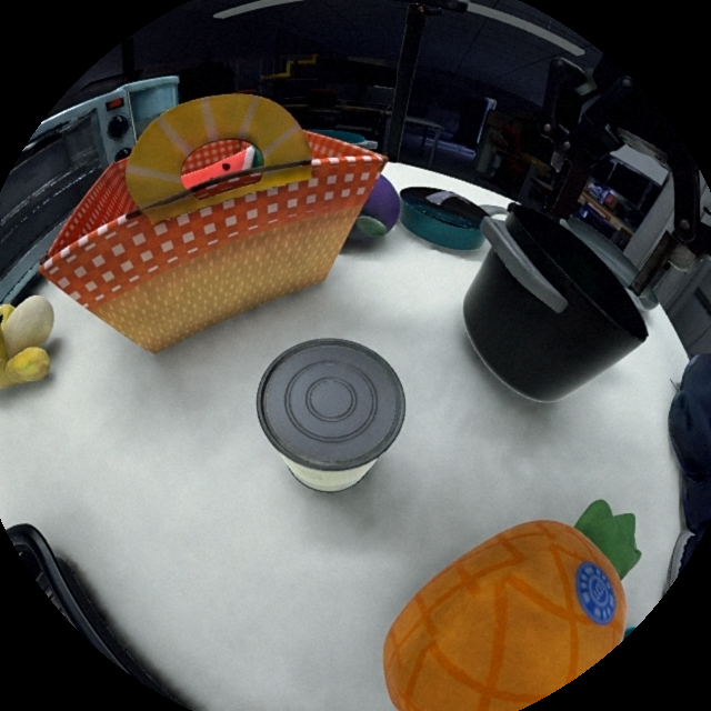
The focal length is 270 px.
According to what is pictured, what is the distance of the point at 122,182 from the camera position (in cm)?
17.2

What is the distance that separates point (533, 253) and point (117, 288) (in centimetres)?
19.1

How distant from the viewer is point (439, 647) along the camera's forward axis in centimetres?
3.4

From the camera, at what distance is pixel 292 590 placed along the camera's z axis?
85 mm

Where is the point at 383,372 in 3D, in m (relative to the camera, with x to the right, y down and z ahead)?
(0.009, 0.005, 0.084)

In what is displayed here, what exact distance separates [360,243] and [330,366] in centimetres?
18.7

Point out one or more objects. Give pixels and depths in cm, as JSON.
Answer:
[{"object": "red checkered basket", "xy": [297, 201], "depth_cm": 11.7}, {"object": "teal pan", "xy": [450, 240], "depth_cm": 23.9}, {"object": "small tin can", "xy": [343, 400], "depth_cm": 7.7}, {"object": "black pot", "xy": [540, 307], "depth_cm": 10.3}]

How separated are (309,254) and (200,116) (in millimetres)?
106

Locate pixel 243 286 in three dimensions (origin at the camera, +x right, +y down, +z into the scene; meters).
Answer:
(-0.067, -0.042, 0.148)

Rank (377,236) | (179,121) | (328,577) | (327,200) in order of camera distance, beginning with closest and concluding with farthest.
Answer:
1. (179,121)
2. (328,577)
3. (327,200)
4. (377,236)

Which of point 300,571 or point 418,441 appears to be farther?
point 418,441

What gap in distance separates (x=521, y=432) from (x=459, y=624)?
13.2 cm

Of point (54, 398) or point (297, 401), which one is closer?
point (297, 401)

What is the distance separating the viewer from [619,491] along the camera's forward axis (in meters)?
0.12

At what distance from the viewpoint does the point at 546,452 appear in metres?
0.13

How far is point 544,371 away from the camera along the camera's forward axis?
0.12 metres

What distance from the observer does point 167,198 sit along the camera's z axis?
7.4 cm

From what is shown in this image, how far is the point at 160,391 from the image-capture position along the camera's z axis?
5.19 inches
